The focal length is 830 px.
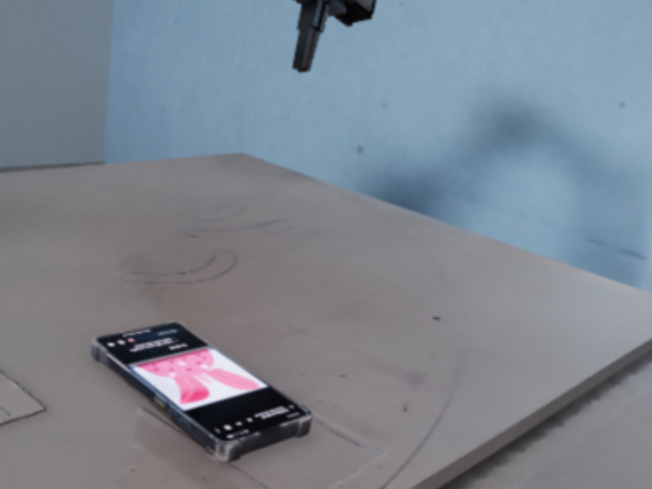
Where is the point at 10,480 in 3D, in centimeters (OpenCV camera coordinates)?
(-17.7, 13.2, 46.3)

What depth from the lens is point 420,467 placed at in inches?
21.28

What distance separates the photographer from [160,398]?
549mm

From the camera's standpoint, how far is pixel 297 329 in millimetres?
719

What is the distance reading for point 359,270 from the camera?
892 mm

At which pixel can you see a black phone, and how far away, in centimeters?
(231, 422), 53.1 centimeters

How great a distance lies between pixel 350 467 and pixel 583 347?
13.36 inches

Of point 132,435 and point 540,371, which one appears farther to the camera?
point 540,371

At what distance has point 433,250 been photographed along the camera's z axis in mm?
998

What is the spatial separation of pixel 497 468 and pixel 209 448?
0.738 feet

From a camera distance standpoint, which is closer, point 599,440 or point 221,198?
point 599,440

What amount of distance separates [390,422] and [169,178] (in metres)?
0.644

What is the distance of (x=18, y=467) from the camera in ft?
1.558

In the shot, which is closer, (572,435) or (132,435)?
(132,435)

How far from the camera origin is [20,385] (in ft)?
1.840

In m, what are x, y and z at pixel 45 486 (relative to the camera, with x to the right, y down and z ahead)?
(-0.157, 0.136, 0.462)

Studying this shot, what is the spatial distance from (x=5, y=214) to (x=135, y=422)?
1.466 feet

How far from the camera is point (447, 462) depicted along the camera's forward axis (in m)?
0.551
